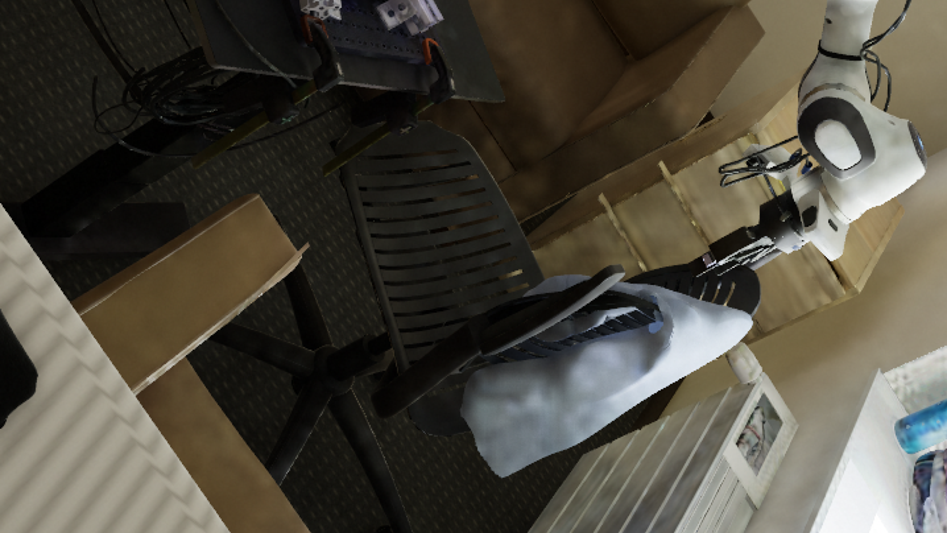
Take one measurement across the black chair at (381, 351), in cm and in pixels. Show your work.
Real span ≈ 56.9 cm
Endpoints: (266, 459), (518, 224)
Span in pixels = √((518 - 266)² + (459 - 224)²) = 345 px
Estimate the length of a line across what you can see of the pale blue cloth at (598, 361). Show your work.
Real span ≈ 40.8 cm
Endpoints: (474, 439), (699, 299)
Span in pixels = √((699 - 474)² + (439 - 299)²) = 265 px
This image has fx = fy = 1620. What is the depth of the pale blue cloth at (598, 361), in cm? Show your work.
Distance from the camera = focal length × real span / span in pixels = 1620 × 40.8 / 265 = 249.4 cm
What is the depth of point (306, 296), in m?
2.799
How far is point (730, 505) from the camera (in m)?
2.746
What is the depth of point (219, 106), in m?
2.176
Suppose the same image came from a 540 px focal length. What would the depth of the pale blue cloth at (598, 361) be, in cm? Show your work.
Distance from the camera = focal length × real span / span in pixels = 540 × 40.8 / 265 = 83.1 cm
